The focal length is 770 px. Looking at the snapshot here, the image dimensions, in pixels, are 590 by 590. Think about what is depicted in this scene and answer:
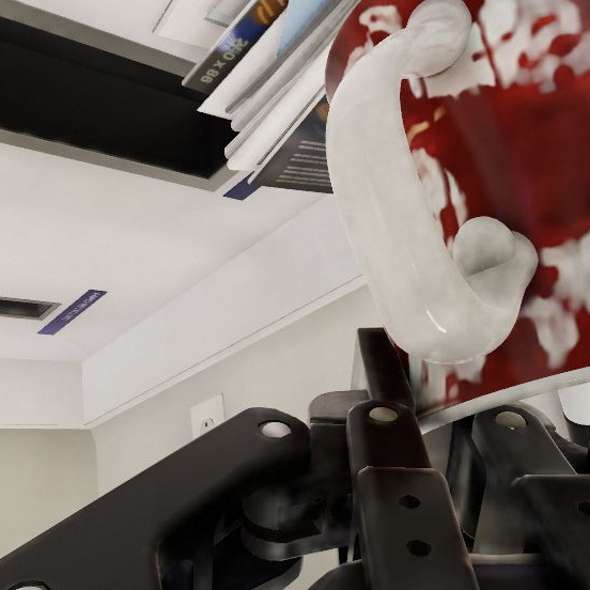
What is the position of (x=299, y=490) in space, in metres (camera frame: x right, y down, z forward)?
(0.001, 0.030, 0.120)

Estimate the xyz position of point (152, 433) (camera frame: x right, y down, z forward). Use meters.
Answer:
(-0.202, 0.195, 1.098)

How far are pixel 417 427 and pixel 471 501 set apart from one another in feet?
0.061

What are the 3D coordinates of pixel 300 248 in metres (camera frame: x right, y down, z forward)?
(0.006, -0.050, 0.829)

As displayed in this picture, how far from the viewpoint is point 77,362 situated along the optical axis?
1.239 meters

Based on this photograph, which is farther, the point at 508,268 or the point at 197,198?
the point at 197,198

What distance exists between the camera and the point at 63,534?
0.096 m

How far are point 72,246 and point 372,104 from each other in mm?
776

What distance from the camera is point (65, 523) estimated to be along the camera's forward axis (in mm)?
98

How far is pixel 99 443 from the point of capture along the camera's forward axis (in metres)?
1.225

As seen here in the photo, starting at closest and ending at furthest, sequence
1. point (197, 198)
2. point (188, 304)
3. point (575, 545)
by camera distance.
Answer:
point (575, 545), point (197, 198), point (188, 304)

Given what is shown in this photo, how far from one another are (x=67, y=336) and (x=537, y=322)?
1.054 m

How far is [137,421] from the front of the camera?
113.3cm

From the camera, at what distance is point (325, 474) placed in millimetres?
121

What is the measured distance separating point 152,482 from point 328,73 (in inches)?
4.49

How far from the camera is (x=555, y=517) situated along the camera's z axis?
0.323 ft

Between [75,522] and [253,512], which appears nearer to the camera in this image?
[75,522]

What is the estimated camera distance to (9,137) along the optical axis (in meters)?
0.633

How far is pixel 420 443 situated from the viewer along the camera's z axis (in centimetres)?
12.1

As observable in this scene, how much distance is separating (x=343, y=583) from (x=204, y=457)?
0.029 m

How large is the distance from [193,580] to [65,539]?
0.069 feet

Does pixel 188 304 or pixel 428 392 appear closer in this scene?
pixel 428 392

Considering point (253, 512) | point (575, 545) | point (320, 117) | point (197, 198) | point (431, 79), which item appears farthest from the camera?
point (197, 198)
